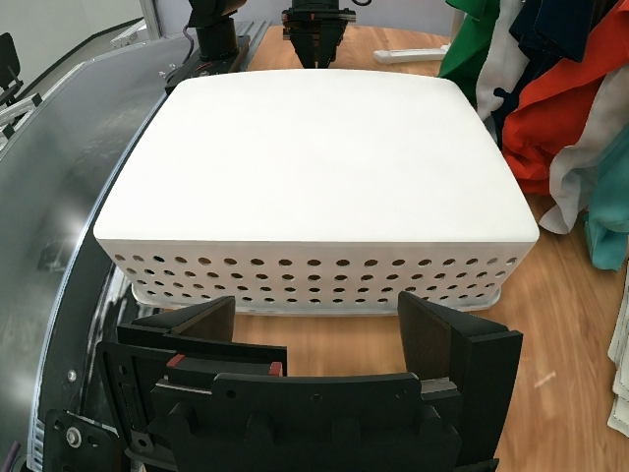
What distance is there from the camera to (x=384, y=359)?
0.180 metres

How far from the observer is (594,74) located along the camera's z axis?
117 millimetres

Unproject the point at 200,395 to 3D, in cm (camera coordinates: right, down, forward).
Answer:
(-2.9, 4.0, 6.3)

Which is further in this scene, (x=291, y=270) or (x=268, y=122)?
(x=268, y=122)

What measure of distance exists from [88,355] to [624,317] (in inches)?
19.22

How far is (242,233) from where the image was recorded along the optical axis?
140mm

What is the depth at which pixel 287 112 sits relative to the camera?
197 mm

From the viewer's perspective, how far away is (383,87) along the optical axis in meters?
0.221

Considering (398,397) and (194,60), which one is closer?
(398,397)

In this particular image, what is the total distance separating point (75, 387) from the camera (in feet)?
0.505

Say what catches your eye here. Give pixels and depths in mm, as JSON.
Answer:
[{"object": "white plastic basket", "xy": [371, 146], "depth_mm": 175}]

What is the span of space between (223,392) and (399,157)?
15.6 centimetres

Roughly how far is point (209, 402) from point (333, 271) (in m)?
0.107

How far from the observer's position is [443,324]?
0.099 meters

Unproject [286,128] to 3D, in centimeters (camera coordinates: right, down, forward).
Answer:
(-1.9, -7.1, 18.6)

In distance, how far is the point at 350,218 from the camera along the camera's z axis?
0.144 m

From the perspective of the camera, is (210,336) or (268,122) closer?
(210,336)

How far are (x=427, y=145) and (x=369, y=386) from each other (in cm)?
16.2
